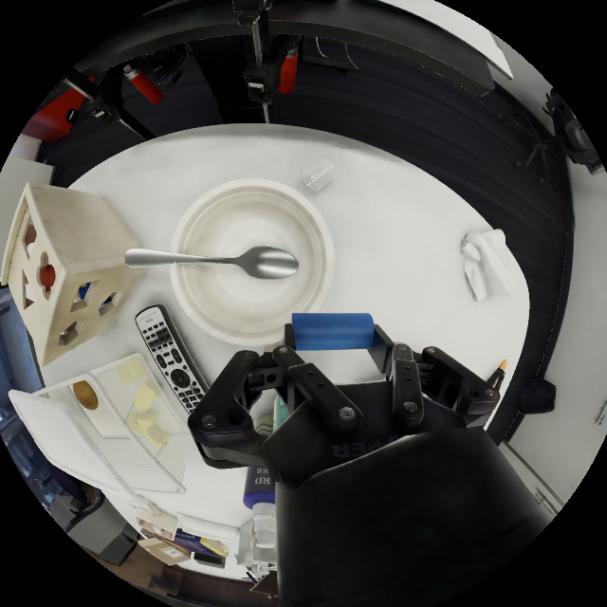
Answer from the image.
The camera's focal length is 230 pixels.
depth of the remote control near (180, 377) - 10.0in
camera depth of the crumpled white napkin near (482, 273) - 10.6in
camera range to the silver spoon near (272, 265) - 9.6in
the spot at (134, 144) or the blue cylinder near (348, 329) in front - the blue cylinder near (348, 329)
